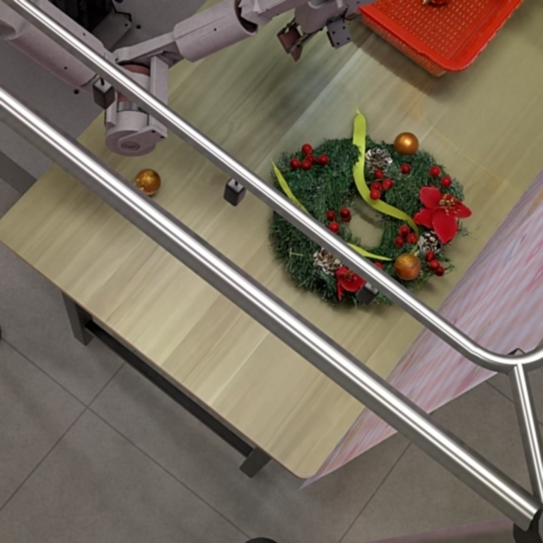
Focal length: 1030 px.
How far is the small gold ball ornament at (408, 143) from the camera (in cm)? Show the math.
Physical size ≈ 3.8 cm
Edges: (393, 143), (419, 143)
Size in the image = 419 − 393 = 26 px
Distance = focal length × physical size ÷ size in the image = 1030 × 3.8 ÷ 26 = 150.5 cm
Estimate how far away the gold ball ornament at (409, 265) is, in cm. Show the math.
Physical size ≈ 3.8 cm
Edges: (394, 267), (420, 264)
Size in the image = √((420 − 394)² + (267 − 264)²) = 26 px
Distance = focal length × physical size ÷ size in the image = 1030 × 3.8 ÷ 26 = 150.5 cm
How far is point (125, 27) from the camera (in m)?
2.030
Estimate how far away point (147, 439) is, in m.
2.210
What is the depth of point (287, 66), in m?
1.675
